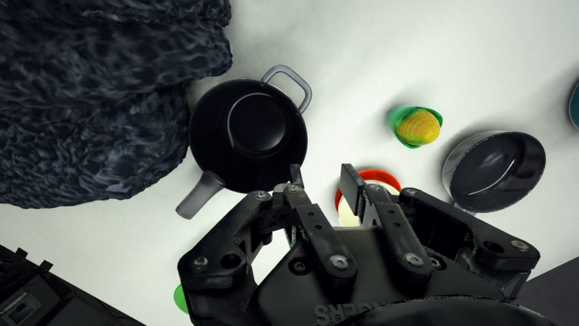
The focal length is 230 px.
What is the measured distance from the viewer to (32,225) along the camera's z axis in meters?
0.37

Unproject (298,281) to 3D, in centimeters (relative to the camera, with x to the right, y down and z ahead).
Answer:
(0.3, 4.0, 7.5)

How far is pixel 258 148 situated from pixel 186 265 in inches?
9.38

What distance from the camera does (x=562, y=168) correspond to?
1.046 ft

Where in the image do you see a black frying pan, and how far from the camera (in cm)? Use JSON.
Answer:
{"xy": [500, 166], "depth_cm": 31.5}

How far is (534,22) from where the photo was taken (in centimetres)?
25.1

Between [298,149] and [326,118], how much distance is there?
6.6 cm

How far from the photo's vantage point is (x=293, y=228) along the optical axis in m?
0.11

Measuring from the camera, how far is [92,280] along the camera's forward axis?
415mm

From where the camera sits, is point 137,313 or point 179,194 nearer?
point 179,194

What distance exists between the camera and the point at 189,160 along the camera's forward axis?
0.32 meters

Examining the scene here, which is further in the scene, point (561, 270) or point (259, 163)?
point (561, 270)

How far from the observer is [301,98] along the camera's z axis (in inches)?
11.23

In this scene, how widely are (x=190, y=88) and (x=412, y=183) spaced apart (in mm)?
332

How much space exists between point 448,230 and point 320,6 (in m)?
0.25

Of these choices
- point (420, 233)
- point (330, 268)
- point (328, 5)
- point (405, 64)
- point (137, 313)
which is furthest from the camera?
point (137, 313)

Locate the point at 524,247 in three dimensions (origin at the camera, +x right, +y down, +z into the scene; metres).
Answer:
(0.089, 0.032, 0.086)

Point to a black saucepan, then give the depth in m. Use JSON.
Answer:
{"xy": [234, 128], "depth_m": 0.299}

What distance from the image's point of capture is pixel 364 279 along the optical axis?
0.250 ft
